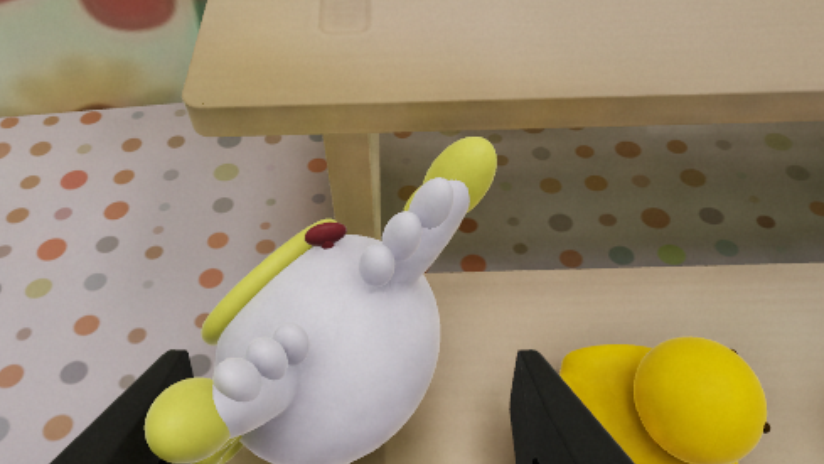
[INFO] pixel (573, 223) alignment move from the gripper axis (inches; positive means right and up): 3, -2
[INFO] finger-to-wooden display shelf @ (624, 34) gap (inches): 3
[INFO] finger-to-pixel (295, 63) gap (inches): 2
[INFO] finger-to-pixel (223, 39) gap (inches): 3
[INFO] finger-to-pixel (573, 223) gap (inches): 6
